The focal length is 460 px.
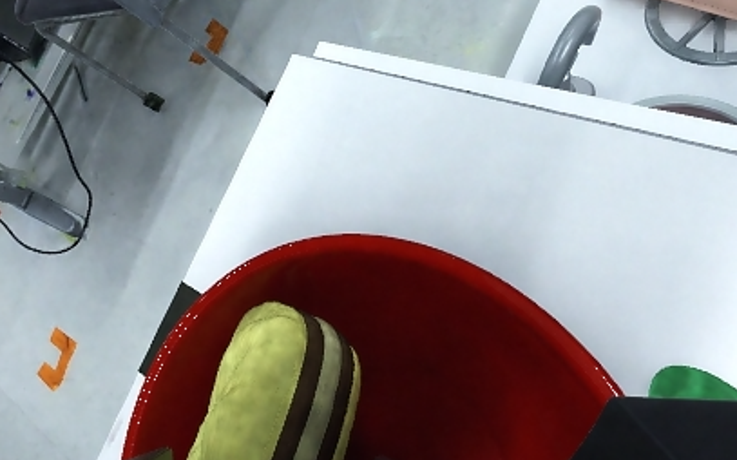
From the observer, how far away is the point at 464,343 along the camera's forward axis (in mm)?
169

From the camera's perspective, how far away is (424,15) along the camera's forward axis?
113.9 cm

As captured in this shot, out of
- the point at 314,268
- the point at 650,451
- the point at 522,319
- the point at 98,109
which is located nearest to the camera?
the point at 650,451

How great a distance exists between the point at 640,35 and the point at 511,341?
53.6 centimetres

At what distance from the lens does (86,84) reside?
1490 millimetres

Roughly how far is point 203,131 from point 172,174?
0.520ft

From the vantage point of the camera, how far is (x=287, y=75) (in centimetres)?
22.8

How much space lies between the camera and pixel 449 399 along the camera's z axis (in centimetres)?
17.6

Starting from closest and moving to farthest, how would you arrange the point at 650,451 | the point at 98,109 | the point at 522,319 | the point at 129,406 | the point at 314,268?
1. the point at 650,451
2. the point at 522,319
3. the point at 314,268
4. the point at 129,406
5. the point at 98,109

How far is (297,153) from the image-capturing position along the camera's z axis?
0.22 metres

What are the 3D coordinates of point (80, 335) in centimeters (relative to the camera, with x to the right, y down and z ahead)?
(-85.7, 30.8, 127.0)

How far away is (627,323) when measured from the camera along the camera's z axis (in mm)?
169

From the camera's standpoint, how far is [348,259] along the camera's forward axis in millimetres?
152

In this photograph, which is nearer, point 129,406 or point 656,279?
point 656,279

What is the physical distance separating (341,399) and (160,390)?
67 mm

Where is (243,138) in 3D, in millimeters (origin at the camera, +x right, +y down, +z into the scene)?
(-361, -260, 1232)

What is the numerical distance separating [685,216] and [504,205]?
0.175 ft

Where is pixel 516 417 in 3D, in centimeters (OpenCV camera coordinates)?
(4.4, 5.8, 16.4)

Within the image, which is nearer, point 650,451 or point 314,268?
point 650,451

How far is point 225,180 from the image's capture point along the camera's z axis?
122.3 centimetres

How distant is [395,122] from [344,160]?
0.03 metres

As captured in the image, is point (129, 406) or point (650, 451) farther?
point (129, 406)

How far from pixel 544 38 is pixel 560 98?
45.4cm
